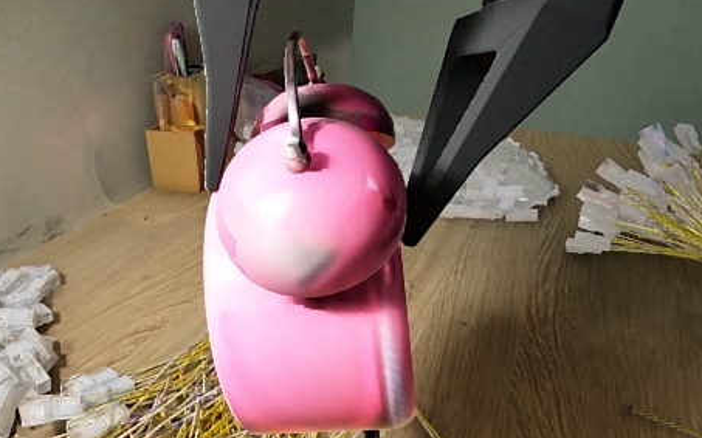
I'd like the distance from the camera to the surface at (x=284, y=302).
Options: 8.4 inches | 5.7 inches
5.7 inches
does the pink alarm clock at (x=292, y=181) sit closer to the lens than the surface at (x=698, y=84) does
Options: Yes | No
Yes
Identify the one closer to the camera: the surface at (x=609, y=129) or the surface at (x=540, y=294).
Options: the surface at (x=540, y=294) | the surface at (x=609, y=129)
the surface at (x=540, y=294)
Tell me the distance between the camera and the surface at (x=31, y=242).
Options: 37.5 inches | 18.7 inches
18.7 inches
